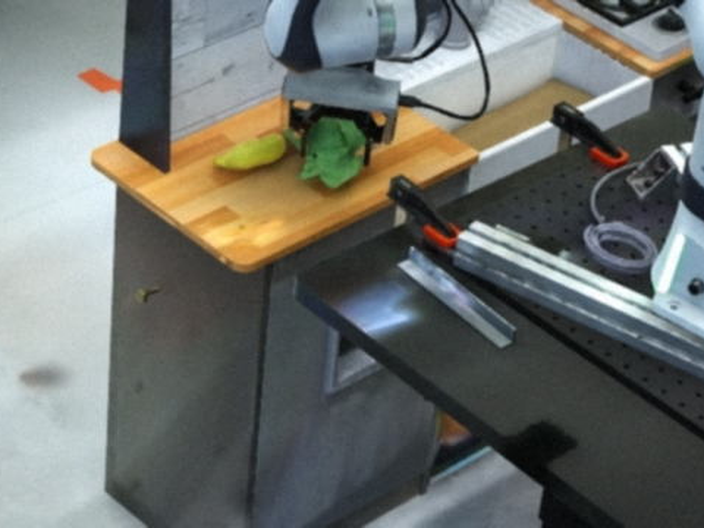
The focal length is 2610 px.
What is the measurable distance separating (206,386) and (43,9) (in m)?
1.459

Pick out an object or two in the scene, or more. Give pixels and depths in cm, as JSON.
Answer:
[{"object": "angle bar", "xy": [492, 324], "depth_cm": 273.6}, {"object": "yellow banana", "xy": [253, 159], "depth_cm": 316.4}]

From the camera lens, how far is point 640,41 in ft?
11.418

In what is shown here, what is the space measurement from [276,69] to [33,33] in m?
1.277

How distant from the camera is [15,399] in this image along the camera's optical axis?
3.686m

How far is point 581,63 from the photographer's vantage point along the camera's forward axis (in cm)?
353.5

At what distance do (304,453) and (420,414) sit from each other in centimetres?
21.5

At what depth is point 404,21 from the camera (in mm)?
2912

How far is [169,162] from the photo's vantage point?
3.155 meters

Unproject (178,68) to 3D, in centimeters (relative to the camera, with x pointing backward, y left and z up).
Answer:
(-316.3, 21.0, 23.7)

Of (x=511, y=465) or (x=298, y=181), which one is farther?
(x=511, y=465)

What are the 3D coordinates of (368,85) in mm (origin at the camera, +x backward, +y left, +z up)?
(-3008, -19, 205)

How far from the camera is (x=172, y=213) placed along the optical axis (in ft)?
10.153

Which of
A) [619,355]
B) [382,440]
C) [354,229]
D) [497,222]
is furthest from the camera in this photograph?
[382,440]

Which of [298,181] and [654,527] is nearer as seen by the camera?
[654,527]

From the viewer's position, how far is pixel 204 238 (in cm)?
306.0

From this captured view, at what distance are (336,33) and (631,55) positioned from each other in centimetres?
70.5

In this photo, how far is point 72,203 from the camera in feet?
13.397
